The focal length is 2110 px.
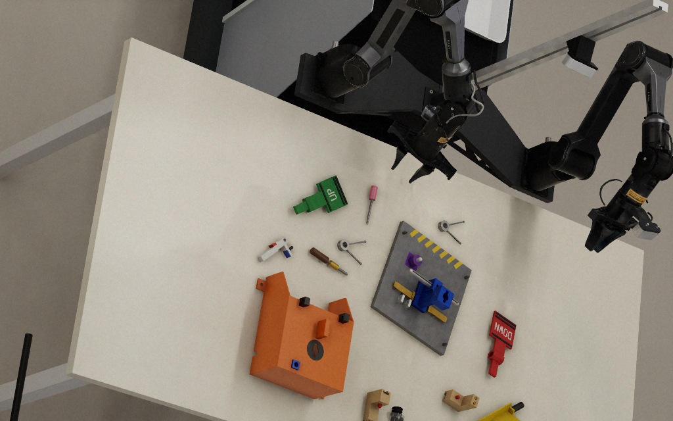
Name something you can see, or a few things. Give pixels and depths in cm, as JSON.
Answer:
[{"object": "hood", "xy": [290, 354], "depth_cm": 412.1}, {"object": "contact block", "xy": [471, 399], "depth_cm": 443.3}, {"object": "pillar", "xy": [440, 300], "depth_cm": 438.0}]

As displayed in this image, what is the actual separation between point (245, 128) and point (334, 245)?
12.23 inches

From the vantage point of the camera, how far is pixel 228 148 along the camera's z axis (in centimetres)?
426.3

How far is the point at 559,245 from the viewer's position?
4.781 meters

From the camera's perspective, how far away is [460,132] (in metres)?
4.640

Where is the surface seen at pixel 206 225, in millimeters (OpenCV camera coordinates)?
(-259, 29, 4186)

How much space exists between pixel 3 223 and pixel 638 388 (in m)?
2.019

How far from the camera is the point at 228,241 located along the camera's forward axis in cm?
421.1

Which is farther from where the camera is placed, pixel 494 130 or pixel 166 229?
pixel 494 130

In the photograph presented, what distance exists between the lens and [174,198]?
415.4 cm

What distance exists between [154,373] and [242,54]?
3.967ft

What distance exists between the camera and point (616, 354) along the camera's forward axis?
15.787ft

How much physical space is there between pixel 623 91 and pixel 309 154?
724mm

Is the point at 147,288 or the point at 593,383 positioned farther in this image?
the point at 593,383

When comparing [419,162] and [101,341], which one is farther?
[419,162]

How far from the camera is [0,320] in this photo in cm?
471.5

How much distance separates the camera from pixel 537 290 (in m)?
4.705

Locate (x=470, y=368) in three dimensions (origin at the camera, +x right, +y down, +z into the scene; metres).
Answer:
(0.289, 0.338, 4.531)
